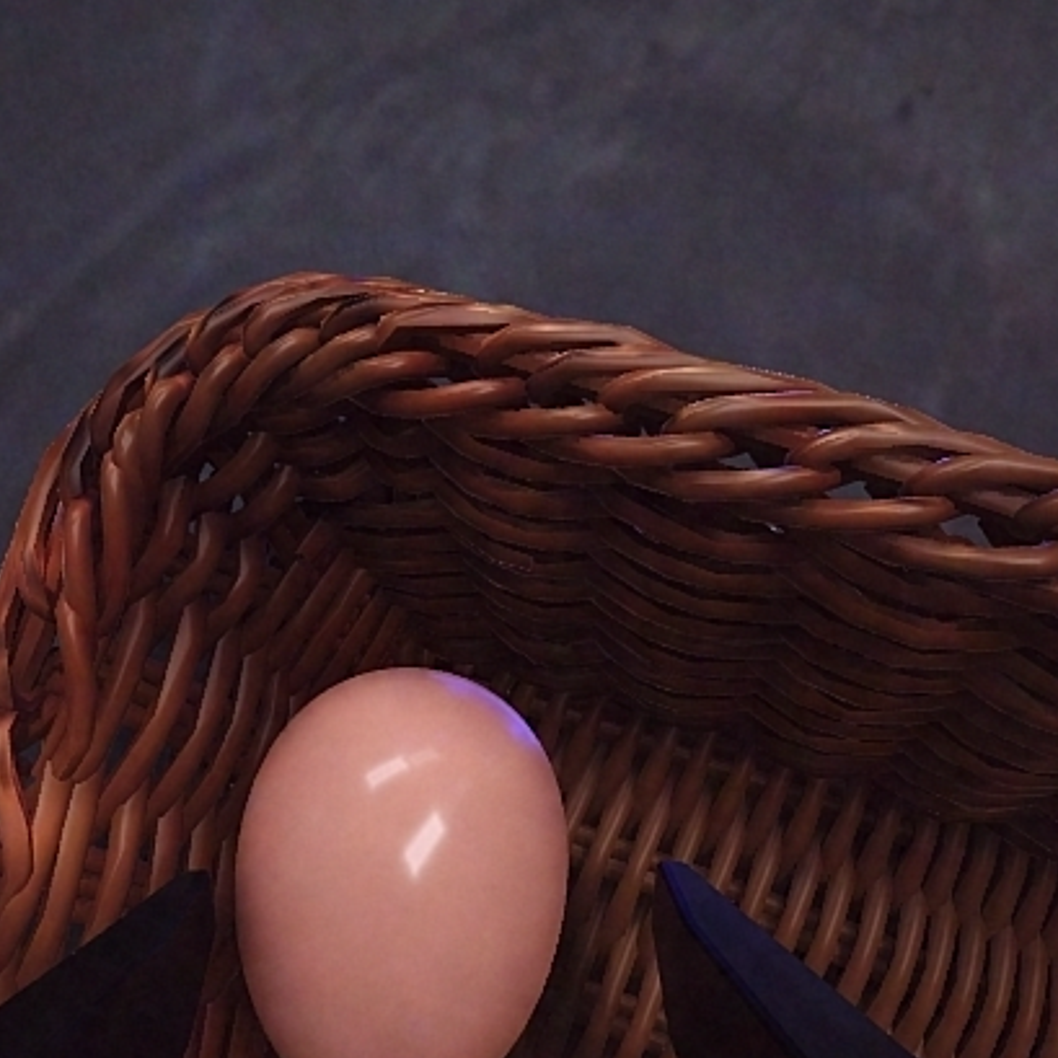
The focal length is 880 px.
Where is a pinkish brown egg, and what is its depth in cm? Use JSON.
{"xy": [342, 945], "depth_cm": 9.5}
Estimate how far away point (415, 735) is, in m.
0.103
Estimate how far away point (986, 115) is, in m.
0.153
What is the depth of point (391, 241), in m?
0.168
